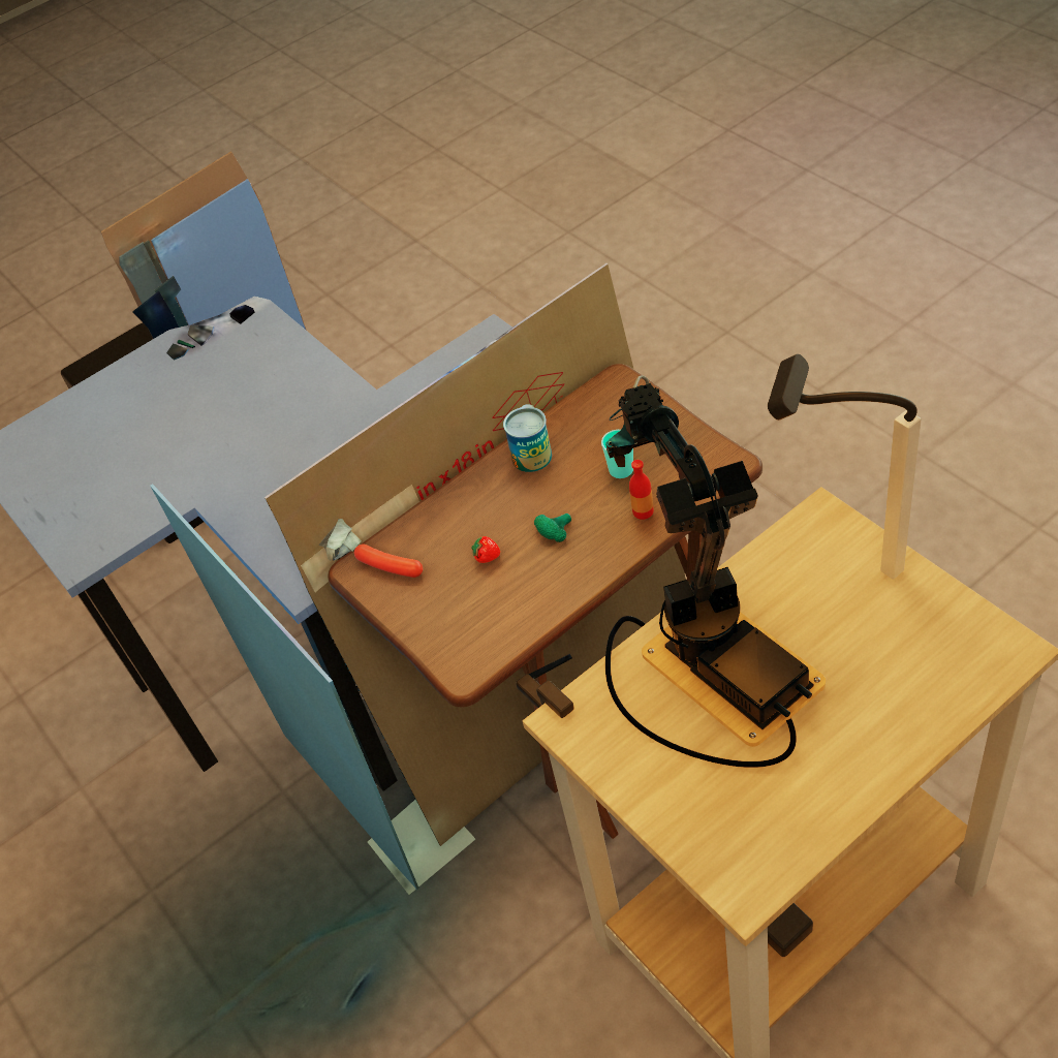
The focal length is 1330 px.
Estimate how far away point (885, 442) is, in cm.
294.1
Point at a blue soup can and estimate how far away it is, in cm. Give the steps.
Pixel: (532, 460)
Edge pixels: (510, 453), (550, 445)
Size in the image = sqrt((550 - 510)^2 + (453 - 445)^2) = 41 px
Real size: about 6.4 cm
Distance = focal length * real size / size in the image = 1330 * 6.4 / 41 = 207.6 cm
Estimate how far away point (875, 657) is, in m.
1.774
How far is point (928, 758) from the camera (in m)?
1.668
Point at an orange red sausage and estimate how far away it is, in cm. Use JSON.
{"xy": [361, 552], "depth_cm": 198.7}
